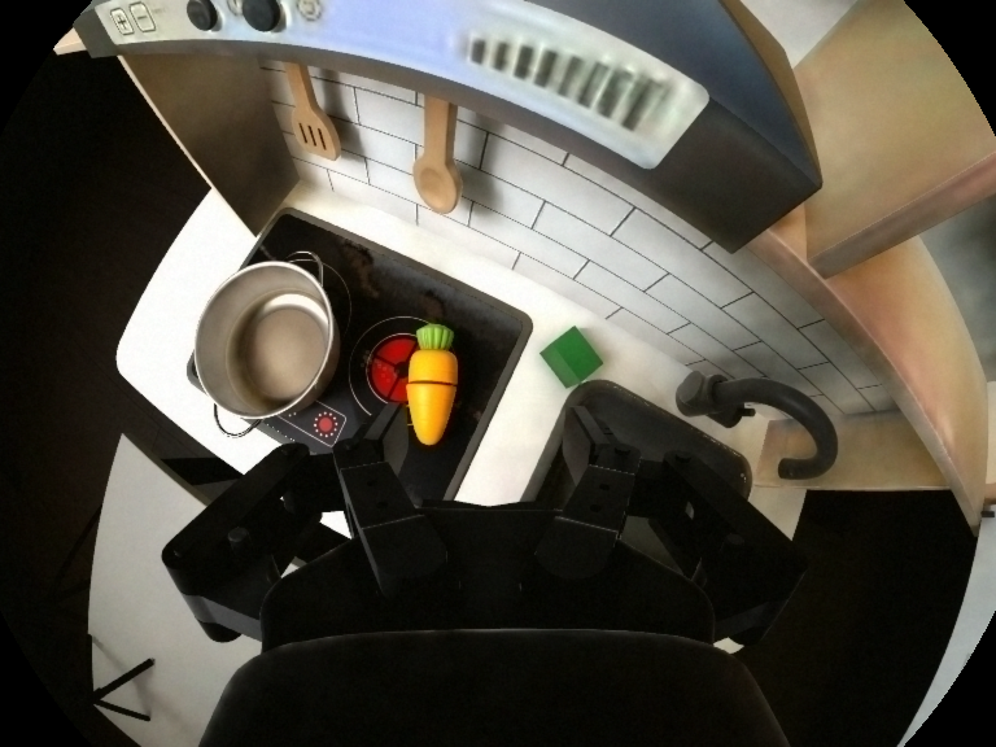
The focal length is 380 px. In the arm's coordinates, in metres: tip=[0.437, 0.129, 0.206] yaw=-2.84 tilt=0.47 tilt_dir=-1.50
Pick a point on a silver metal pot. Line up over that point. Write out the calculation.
Silver metal pot: at (249, 339)
Where the gripper would land: (461, 434)
Gap right in the picture ≈ -0.194 m
Gap up in the picture ≈ 0.072 m
Picture right, in the arm's axes = (cos(yaw), sin(yaw)) = (cos(-2.84), sin(-2.84)) = (-0.955, -0.297)
Picture up, in the arm's axes = (-sin(yaw), cos(yaw)) = (0.297, -0.955)
Move = gap right * picture right + gap up * picture up = -0.194 * (-0.955, -0.297) + 0.072 * (0.297, -0.955) = (0.207, -0.011) m
New position = tip + move = (0.437, 0.129) + (0.207, -0.011) = (0.644, 0.118) m
Distance to move = sqrt(0.207^2 + (-0.011)^2) = 0.207 m
Lined up before moving (within 0.02 m)? 0.207 >= 0.02, so no
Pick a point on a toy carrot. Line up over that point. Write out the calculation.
Toy carrot: at (423, 397)
Where the gripper would land: (461, 434)
Gap right in the picture ≈ -0.031 m
Gap up in the picture ≈ 0.025 m
Picture right, in the arm's axes = (cos(yaw), sin(yaw)) = (cos(-2.84), sin(-2.84)) = (-0.955, -0.297)
Picture up, in the arm's axes = (-sin(yaw), cos(yaw)) = (0.297, -0.955)
Move = gap right * picture right + gap up * picture up = -0.031 * (-0.955, -0.297) + 0.025 * (0.297, -0.955) = (0.037, -0.015) m
New position = tip + move = (0.437, 0.129) + (0.037, -0.015) = (0.474, 0.114) m
Distance to move = sqrt(0.037^2 + (-0.015)^2) = 0.040 m
Lined up before moving (within 0.02 m)? 0.040 >= 0.02, so no
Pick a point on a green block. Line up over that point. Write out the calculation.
Green block: at (582, 357)
Where the gripper would land: (461, 434)
Gap right in the picture ≈ 0.091 m
Gap up in the picture ≈ 0.062 m
Picture right, in the arm's axes = (cos(yaw), sin(yaw)) = (cos(-2.84), sin(-2.84)) = (-0.955, -0.297)
Picture up, in the arm's axes = (-sin(yaw), cos(yaw)) = (0.297, -0.955)
Move = gap right * picture right + gap up * picture up = 0.091 * (-0.955, -0.297) + 0.062 * (0.297, -0.955) = (-0.068, -0.086) m
New position = tip + move = (0.437, 0.129) + (-0.068, -0.086) = (0.369, 0.043) m
Distance to move = sqrt((-0.068)^2 + (-0.086)^2) = 0.110 m
Lined up before moving (within 0.02 m)? 0.110 >= 0.02, so no
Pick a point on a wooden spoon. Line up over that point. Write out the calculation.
Wooden spoon: at (428, 171)
Where the gripper would land: (461, 434)
Gap right in the picture ≈ -0.035 m
Gap up in the picture ≈ 0.150 m
Picture right, in the arm's axes = (cos(yaw), sin(yaw)) = (cos(-2.84), sin(-2.84)) = (-0.955, -0.297)
Picture up, in the arm's axes = (-sin(yaw), cos(yaw)) = (0.297, -0.955)
Move = gap right * picture right + gap up * picture up = -0.035 * (-0.955, -0.297) + 0.150 * (0.297, -0.955) = (0.078, -0.133) m
New position = tip + move = (0.437, 0.129) + (0.078, -0.133) = (0.515, -0.004) m
Distance to move = sqrt(0.078^2 + (-0.133)^2) = 0.154 m
Lined up before moving (within 0.02 m)? 0.154 >= 0.02, so no
